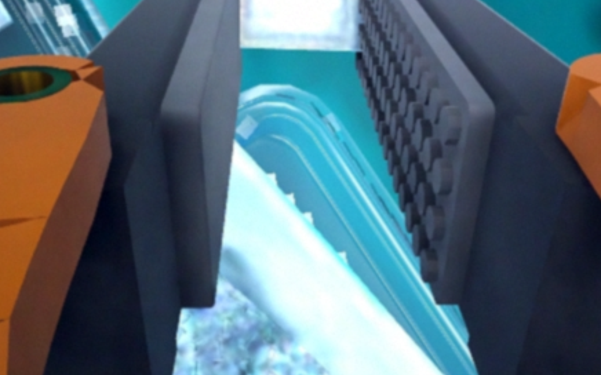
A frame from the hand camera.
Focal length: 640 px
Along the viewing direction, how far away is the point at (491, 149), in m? 0.050 m
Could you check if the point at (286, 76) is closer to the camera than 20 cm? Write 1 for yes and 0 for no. 1
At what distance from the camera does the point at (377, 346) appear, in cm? 15.6 cm
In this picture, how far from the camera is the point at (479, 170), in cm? 5.1 cm
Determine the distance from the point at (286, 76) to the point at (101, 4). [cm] 5.3 cm
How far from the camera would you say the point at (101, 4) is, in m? 0.169 m
